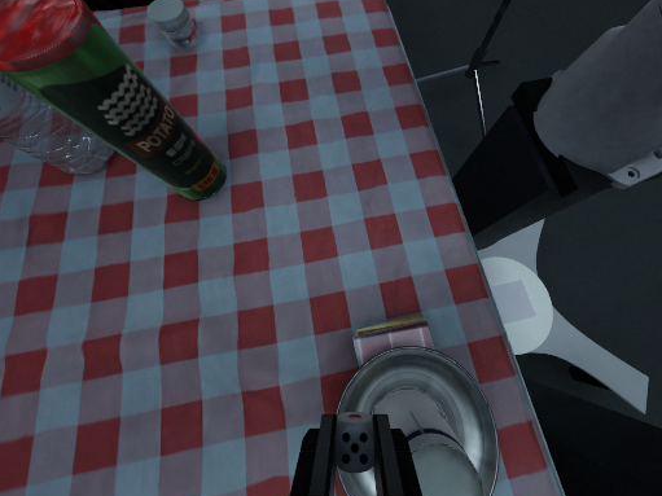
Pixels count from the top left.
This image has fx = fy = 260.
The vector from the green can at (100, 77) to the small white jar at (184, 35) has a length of 30 centimetres.
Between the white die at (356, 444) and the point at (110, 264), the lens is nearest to the white die at (356, 444).
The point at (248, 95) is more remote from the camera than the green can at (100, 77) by 20 centimetres.
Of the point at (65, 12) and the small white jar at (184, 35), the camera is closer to the point at (65, 12).
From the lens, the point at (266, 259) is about 32 centimetres away.
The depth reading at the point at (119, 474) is 29 centimetres.
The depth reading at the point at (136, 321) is 32 centimetres.
